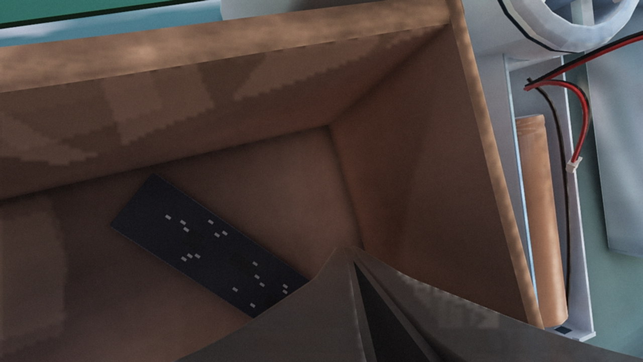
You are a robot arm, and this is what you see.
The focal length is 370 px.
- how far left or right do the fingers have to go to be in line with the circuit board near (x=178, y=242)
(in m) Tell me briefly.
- About 0.050 m left, I think.
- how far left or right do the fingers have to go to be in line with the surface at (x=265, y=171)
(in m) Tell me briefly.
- About 0.025 m left, I think.
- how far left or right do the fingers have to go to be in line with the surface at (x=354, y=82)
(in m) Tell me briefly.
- About 0.002 m right, I think.
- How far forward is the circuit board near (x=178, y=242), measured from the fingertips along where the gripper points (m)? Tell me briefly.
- Something like 0.013 m.
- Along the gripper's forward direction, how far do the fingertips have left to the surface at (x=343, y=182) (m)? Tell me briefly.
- About 0.039 m, forward only.
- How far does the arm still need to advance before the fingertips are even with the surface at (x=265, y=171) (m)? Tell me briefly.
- 0.036 m forward.
